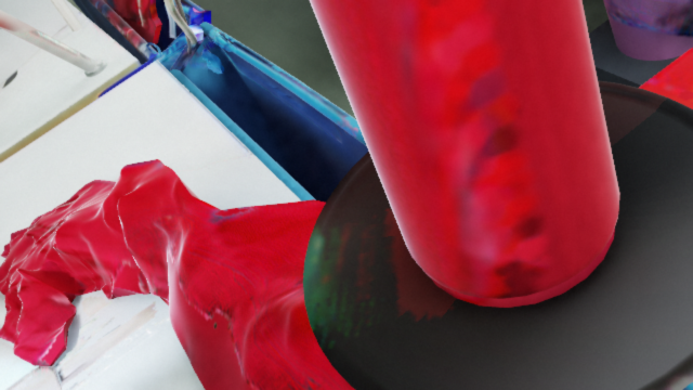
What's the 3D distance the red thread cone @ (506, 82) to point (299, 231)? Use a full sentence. A straight line from the red thread cone @ (506, 82) to point (299, 231) would be 0.400 meters long.
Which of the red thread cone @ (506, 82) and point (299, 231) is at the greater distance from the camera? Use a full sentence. From the camera's viewpoint, the farther of the red thread cone @ (506, 82) and point (299, 231) is point (299, 231).
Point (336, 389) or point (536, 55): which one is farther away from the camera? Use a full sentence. Of point (336, 389) and point (536, 55), the more remote from the camera is point (336, 389).
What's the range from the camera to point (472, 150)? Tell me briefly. Along the camera's viewing axis, point (472, 150) is 0.126 meters out.
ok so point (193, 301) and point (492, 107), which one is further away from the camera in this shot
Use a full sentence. Between point (193, 301) and point (492, 107), the one lying at greater depth is point (193, 301).
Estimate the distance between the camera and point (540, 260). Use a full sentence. From where the picture was taken, point (540, 260) is about 0.145 meters away.
